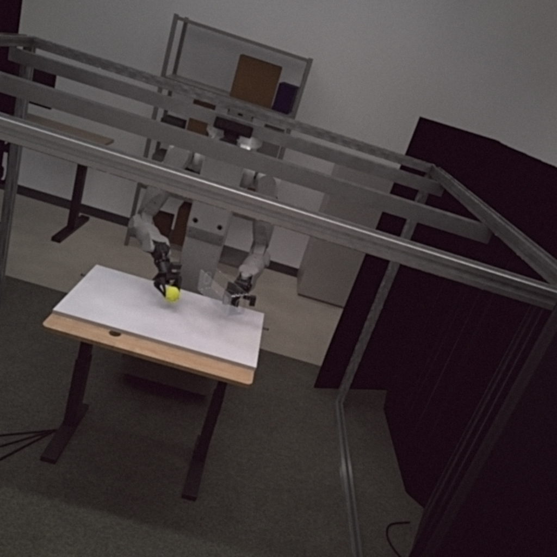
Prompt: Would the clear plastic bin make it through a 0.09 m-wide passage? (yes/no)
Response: no

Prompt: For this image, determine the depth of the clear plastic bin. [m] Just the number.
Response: 2.32

